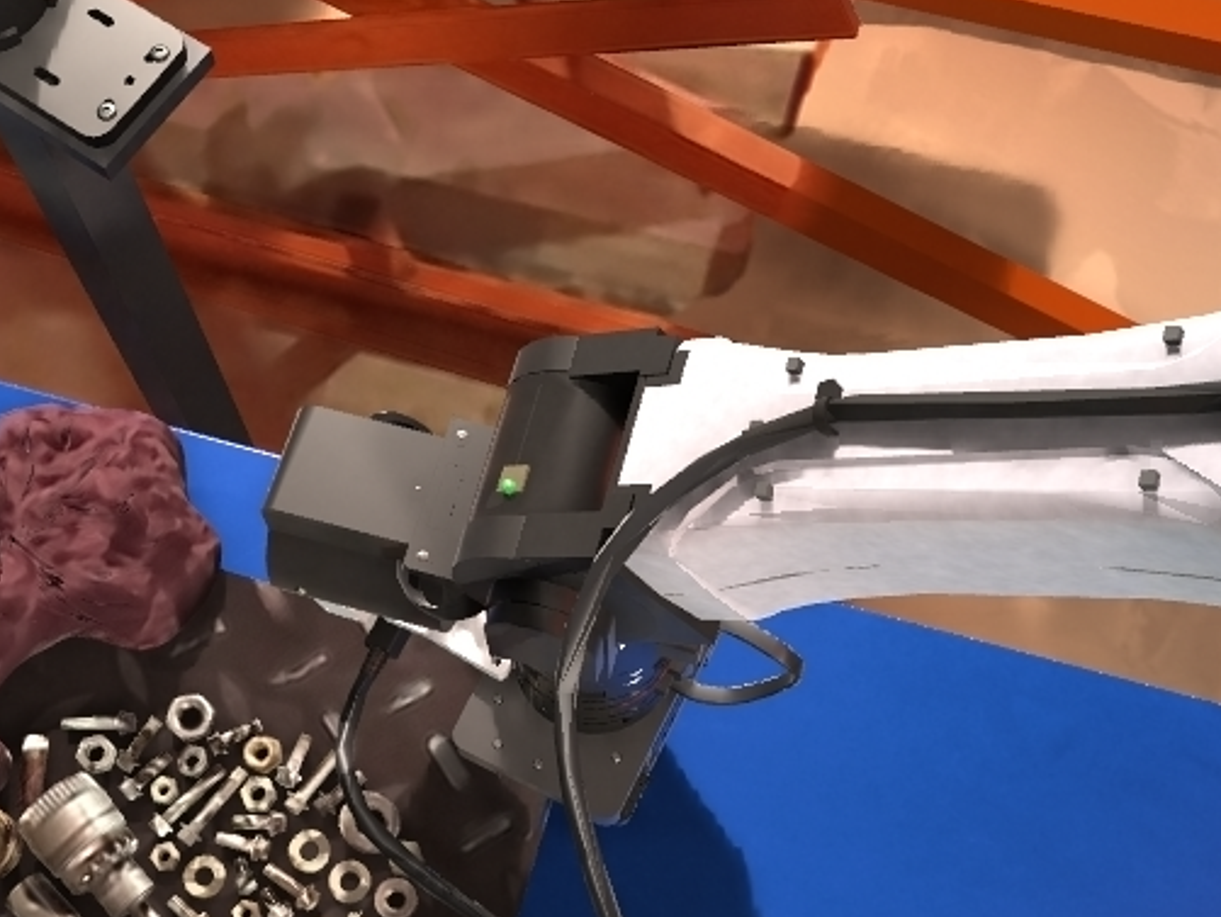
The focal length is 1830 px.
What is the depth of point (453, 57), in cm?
157.9
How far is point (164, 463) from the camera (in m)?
0.774
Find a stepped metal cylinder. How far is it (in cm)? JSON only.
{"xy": [79, 852], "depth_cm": 70.9}
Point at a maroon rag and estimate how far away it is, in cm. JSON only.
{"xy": [66, 490], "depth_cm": 76.0}
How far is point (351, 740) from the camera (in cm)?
66.1
